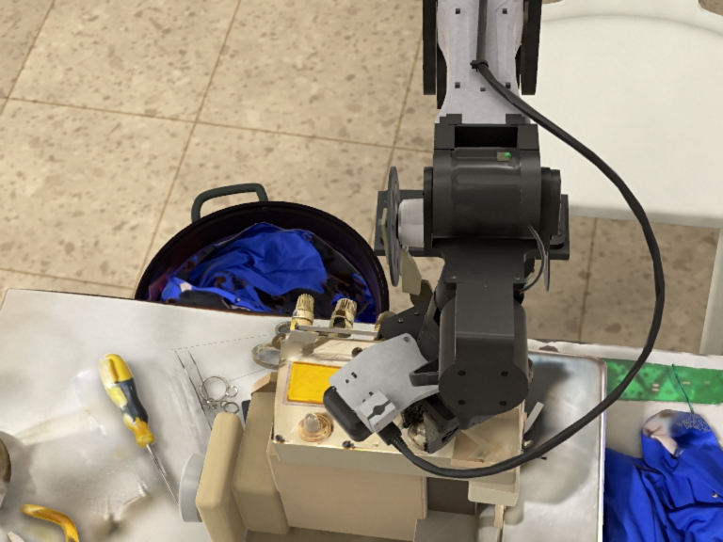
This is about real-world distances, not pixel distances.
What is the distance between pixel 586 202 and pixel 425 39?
2.940 ft

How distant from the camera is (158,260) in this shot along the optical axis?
1.830m

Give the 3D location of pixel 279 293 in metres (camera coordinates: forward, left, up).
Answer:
(1.809, 0.117, -0.031)

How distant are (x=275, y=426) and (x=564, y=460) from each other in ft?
0.905

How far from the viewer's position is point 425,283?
108.1 cm

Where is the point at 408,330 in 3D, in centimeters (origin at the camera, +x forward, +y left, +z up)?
(92.7, -3.4, -4.4)

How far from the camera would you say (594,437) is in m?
1.141

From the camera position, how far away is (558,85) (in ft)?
6.423

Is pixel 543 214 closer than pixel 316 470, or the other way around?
pixel 543 214

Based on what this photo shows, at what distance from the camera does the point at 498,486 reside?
3.361 feet

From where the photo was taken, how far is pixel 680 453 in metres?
1.216

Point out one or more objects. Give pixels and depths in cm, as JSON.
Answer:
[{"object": "yellow handled pliers", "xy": [56, 516], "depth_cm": 121.7}]

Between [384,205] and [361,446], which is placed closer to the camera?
[361,446]

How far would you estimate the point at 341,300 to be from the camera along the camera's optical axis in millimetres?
1103

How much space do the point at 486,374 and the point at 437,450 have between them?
209 mm

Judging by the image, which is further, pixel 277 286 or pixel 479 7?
pixel 277 286

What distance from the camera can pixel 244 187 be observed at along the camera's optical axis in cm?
189.7

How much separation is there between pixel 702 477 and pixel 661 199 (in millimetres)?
717
